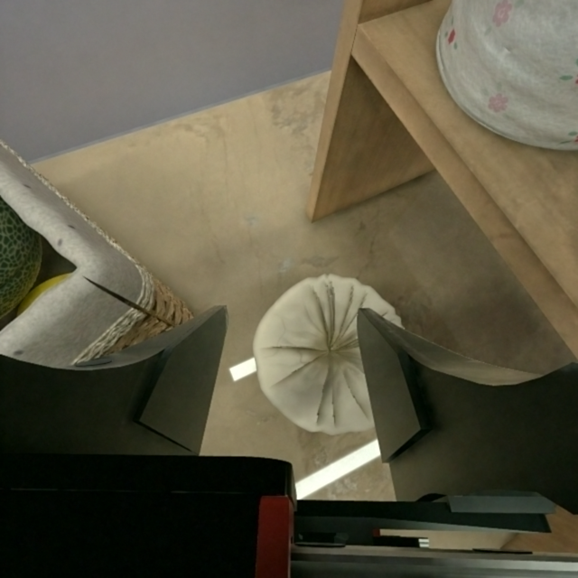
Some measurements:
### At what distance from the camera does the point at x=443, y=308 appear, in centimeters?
That's 34.2 centimeters.

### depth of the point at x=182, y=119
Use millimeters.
Maybe 401 millimeters.

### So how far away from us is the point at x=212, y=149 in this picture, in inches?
The depth is 15.3 inches.

